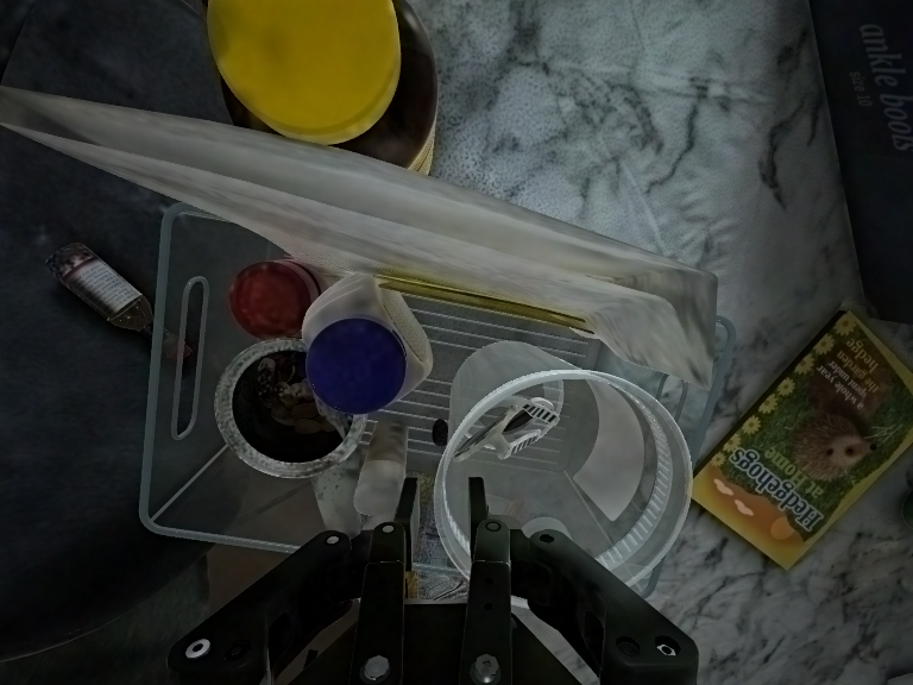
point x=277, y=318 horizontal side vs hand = left
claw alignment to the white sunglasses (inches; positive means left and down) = (-1.0, -0.9)
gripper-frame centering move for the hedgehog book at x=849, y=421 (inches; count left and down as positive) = (-12.5, 0.8)
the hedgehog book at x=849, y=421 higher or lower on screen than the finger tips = higher
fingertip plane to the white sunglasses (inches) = 0.8
